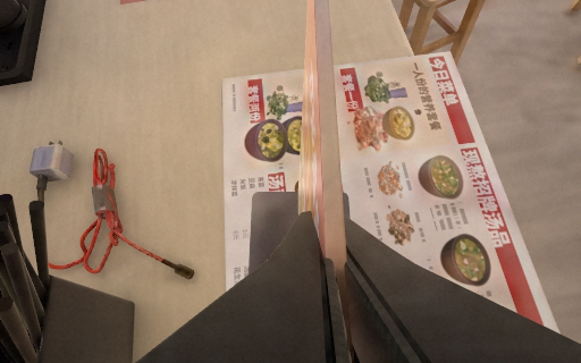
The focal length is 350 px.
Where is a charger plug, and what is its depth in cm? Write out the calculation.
Pixel: (57, 169)
Endpoints: (48, 181), (54, 144)
Size in the image = sqrt((54 - 48)^2 + (181 - 144)^2) = 37 px
True size: about 4.4 cm
Depth = focal length * true size / size in the image = 350 * 4.4 / 37 = 41.6 cm
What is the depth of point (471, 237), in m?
0.352
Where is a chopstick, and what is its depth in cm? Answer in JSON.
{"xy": [8, 321], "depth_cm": 15.4}
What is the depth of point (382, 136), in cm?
40.6
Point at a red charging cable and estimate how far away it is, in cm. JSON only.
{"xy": [106, 209], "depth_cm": 36.5}
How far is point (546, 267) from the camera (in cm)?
104.6
